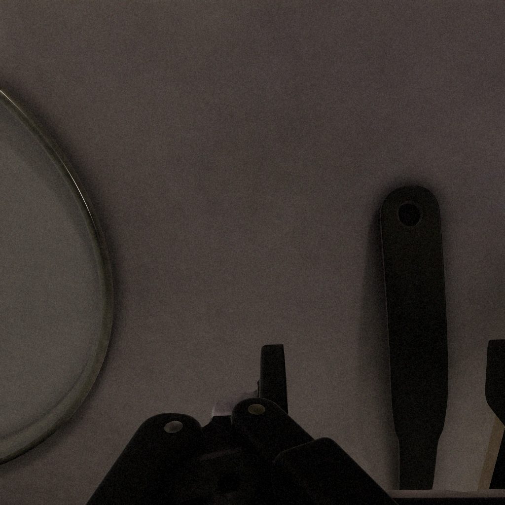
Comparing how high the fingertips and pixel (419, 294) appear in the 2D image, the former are lower.
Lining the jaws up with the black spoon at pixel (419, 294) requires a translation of 1.2 inches right and 0.1 inches up.
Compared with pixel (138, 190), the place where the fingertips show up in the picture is lower.
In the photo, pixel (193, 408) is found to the left of the gripper.
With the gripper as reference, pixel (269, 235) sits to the left.
